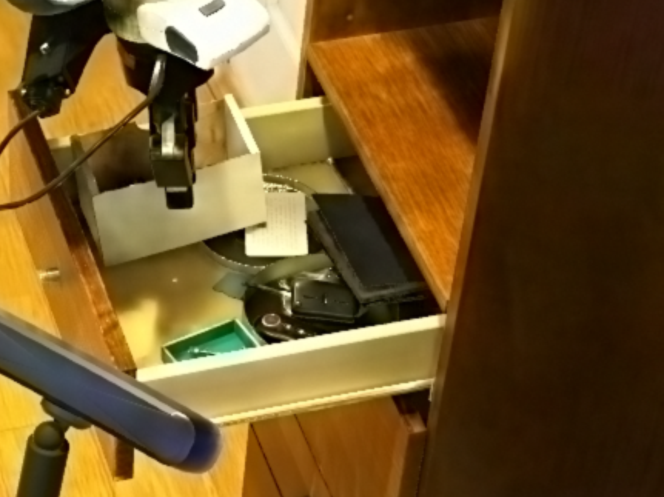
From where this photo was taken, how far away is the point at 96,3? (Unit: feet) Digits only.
5.6
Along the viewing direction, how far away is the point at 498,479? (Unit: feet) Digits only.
6.3
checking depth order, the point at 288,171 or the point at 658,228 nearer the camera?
point at 658,228
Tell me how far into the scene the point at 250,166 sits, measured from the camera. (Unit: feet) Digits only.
6.3
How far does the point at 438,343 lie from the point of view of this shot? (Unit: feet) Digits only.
6.0
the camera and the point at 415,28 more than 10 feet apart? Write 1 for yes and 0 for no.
0
